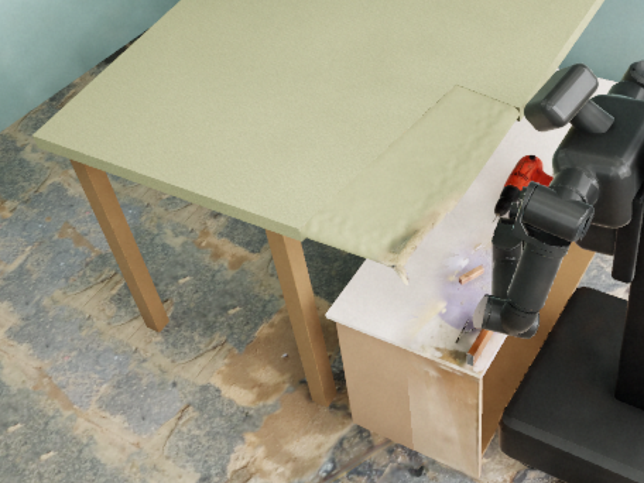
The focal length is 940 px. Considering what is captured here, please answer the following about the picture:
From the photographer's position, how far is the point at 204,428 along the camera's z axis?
2.976 meters

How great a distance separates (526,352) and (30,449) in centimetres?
161.0

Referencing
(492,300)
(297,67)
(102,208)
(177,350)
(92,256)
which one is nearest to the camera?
(492,300)

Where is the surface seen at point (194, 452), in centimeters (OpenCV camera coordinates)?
(-39.9, 65.9, 291.8)

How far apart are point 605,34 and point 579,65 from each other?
1.835 metres

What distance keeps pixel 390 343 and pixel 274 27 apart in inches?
40.37

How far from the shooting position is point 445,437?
264.5 centimetres

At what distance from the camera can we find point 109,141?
2.558 metres

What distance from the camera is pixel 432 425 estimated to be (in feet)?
8.667

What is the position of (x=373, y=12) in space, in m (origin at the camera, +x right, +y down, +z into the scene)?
(0.153, -0.679, 2.802)

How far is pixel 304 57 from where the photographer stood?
2696 millimetres

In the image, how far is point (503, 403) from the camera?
2.787 metres

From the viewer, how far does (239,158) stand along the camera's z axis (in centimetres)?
242.8

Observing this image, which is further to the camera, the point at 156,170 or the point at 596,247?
the point at 156,170

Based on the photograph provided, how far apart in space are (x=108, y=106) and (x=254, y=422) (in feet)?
3.518

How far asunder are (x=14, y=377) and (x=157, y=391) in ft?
1.733

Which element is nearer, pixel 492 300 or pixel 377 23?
pixel 492 300

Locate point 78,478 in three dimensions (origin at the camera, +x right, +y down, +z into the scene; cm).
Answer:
(-75.8, 73.6, 291.4)

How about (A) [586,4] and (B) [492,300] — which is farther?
(A) [586,4]

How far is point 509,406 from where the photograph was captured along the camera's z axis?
258.4 centimetres

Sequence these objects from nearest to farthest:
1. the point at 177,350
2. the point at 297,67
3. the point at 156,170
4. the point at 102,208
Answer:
the point at 156,170, the point at 297,67, the point at 102,208, the point at 177,350

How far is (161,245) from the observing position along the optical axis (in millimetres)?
3592

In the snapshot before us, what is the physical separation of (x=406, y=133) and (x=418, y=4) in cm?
58.0
